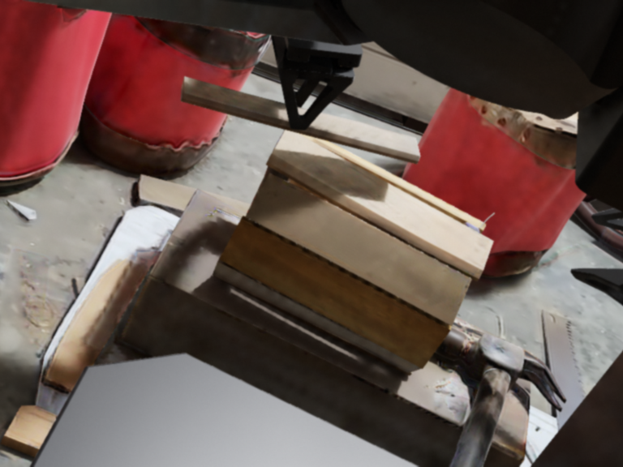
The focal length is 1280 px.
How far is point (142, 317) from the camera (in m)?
1.292
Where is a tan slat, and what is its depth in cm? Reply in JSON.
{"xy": [92, 337], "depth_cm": 129.5}
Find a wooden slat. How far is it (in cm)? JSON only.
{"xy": [238, 108], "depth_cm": 114.2}
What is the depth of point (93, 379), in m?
0.922
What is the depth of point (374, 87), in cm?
187.7
